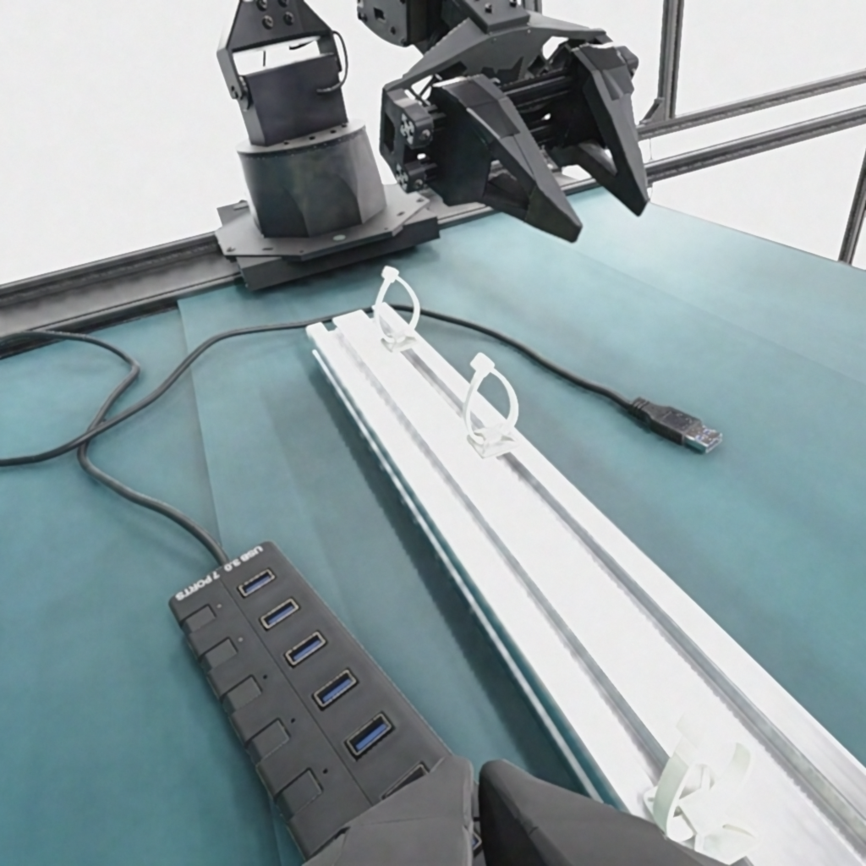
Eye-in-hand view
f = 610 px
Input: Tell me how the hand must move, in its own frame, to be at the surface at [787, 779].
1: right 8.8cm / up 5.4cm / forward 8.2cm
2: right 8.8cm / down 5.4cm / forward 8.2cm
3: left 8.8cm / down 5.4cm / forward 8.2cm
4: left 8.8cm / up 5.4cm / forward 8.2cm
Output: 2
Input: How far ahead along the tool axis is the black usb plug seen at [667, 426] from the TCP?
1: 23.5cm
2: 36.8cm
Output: 1
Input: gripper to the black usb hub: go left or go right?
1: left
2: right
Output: 1
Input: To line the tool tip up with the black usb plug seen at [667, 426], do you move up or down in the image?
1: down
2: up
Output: 2
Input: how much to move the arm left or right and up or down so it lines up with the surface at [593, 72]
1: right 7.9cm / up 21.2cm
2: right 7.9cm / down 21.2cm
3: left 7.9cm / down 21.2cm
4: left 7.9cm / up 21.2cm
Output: 1
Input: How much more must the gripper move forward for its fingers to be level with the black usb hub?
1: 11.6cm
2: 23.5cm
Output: 1
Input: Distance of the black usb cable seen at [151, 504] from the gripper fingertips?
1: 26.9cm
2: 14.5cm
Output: 1
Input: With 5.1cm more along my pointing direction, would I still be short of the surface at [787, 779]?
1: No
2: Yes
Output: 2
